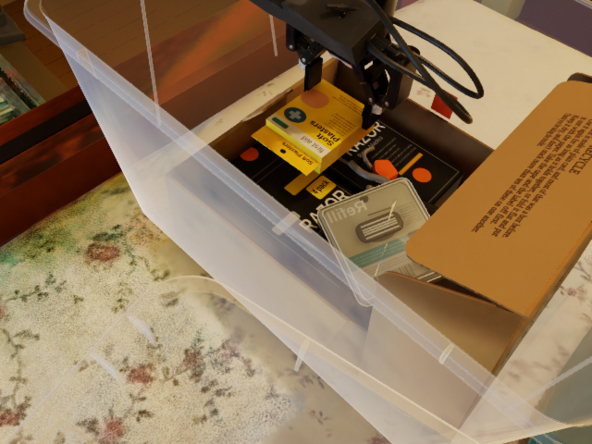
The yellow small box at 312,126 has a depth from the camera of 60.7 cm.
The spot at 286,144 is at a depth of 60.0 cm.
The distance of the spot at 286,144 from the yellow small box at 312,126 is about 3.4 cm.
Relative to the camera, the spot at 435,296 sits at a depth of 39.0 cm.
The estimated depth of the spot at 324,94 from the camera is 63.8 cm.
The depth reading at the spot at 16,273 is 63.0 cm.
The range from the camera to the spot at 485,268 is 38.6 cm.
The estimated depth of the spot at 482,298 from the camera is 62.8 cm.
